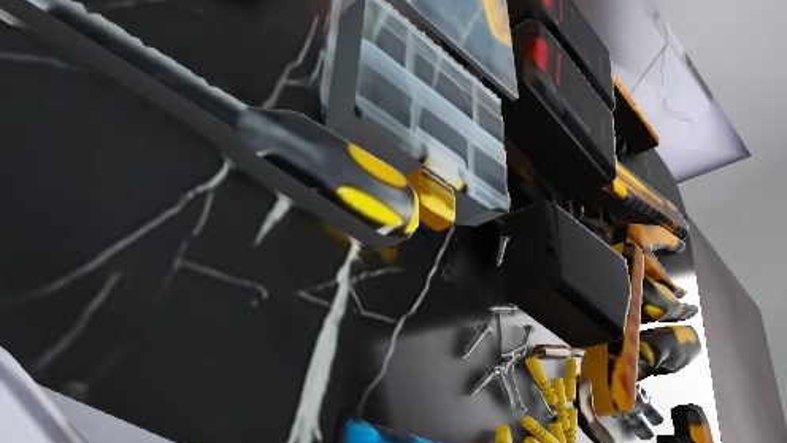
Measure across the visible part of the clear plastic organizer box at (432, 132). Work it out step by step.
True size ≈ 10.4 cm
Edges: (336, 38), (509, 208)
Size in pixels = √((509 - 336)² + (208 - 38)²) = 243 px
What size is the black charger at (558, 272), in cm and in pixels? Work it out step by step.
True size ≈ 7.4 cm
Edges: (504, 230), (625, 325)
Size in pixels = √((625 - 504)² + (325 - 230)²) = 154 px
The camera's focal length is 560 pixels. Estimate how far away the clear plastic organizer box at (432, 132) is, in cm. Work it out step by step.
Depth = focal length · true size / size in pixels = 560 · 10.4 / 243 = 24.0 cm
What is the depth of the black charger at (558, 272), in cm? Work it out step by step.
Depth = focal length · true size / size in pixels = 560 · 7.4 / 154 = 26.9 cm
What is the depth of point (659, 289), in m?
0.341
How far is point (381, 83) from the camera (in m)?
0.214
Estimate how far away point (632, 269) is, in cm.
32.4
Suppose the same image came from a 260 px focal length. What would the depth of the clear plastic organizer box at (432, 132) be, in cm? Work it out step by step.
Depth = focal length · true size / size in pixels = 260 · 10.4 / 243 = 11.1 cm
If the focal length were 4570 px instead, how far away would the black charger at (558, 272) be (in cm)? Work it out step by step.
Depth = focal length · true size / size in pixels = 4570 · 7.4 / 154 = 219.6 cm
